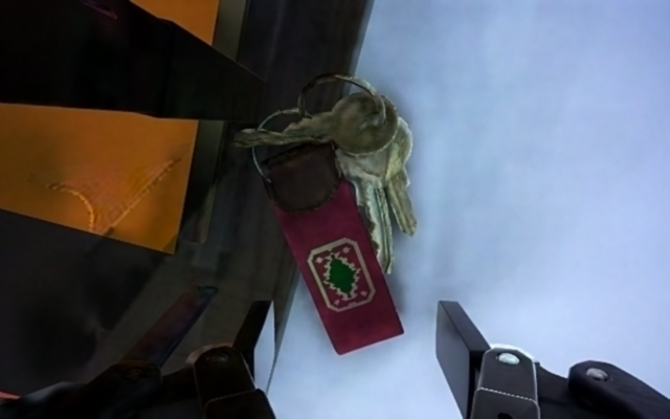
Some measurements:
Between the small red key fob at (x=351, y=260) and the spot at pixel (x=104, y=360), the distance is 40.8 in.
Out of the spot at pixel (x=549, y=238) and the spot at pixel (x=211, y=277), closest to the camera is the spot at pixel (x=549, y=238).
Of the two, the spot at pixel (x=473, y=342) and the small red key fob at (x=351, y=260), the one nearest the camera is the spot at pixel (x=473, y=342).
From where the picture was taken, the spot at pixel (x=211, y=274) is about 36.7 in away.
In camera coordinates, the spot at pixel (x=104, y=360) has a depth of 38.3 in.
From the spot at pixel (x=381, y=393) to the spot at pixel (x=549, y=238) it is 3.7 in.
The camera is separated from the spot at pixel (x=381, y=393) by 7.0 in.
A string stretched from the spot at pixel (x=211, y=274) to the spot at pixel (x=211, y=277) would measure 0.2 in.
